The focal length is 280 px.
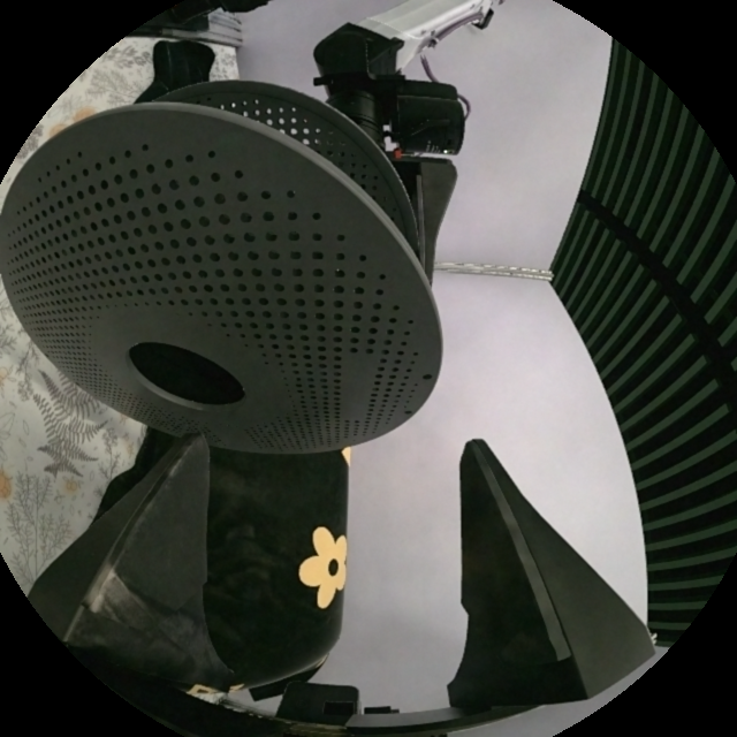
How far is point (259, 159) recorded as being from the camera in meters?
0.036

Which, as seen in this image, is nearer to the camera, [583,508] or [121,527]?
[121,527]

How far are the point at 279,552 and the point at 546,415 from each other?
0.628m

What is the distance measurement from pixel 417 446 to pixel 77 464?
0.560 m

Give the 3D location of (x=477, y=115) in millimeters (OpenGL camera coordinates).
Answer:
(273, 634, -473)

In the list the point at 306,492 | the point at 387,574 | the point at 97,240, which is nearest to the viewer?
the point at 97,240

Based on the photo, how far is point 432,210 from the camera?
4.86 inches

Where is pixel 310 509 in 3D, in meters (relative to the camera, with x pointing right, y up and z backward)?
(-0.068, -0.166, -0.301)

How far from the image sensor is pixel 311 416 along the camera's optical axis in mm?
124

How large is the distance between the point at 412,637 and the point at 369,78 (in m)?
0.750

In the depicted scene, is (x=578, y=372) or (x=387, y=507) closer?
(x=387, y=507)

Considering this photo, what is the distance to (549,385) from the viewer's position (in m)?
0.630

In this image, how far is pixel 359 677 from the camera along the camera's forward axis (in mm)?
291

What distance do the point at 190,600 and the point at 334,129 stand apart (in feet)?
0.560

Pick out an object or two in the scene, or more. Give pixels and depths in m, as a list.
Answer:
- dark grey round spool (164, 237): 0.046 m

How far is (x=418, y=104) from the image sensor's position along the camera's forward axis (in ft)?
0.504

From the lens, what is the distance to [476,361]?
26.76 inches

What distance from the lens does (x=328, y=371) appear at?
92 millimetres
